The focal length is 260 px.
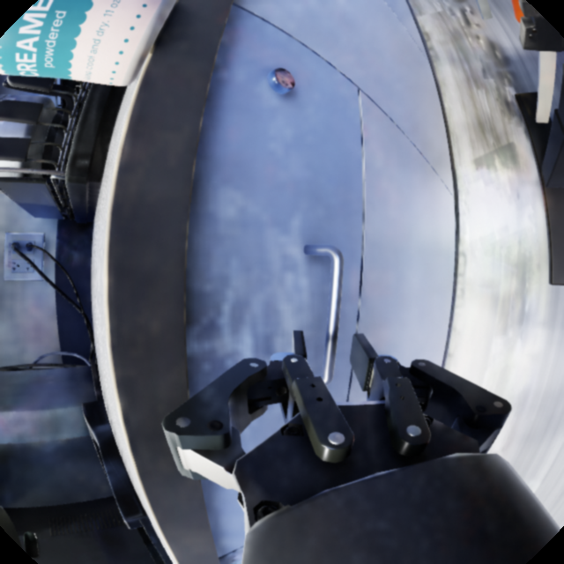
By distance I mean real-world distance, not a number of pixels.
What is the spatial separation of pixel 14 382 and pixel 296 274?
560 millimetres

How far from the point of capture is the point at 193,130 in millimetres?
104

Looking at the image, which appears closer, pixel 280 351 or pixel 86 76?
pixel 86 76

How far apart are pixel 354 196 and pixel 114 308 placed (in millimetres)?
208

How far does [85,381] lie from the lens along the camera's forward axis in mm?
366

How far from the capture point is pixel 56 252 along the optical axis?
0.458 metres

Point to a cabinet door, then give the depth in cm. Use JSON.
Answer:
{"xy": [397, 278], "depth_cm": 29.8}

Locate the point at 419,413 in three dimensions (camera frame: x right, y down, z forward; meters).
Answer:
(0.048, 0.046, 0.072)

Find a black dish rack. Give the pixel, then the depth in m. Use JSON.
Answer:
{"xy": [81, 168], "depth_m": 0.192}

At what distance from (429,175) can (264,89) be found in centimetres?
38.4

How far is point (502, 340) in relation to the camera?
1.827 feet

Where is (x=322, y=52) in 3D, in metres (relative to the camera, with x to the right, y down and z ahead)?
(0.040, -0.227, 0.180)

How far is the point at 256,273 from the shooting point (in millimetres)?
154

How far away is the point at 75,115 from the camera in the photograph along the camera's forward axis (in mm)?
216

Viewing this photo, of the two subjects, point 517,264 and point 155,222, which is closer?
point 155,222

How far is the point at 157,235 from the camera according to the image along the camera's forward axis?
100 mm

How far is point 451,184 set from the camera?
54.9 centimetres

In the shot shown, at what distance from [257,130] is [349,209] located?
4.26 inches

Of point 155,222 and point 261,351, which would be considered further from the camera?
point 261,351
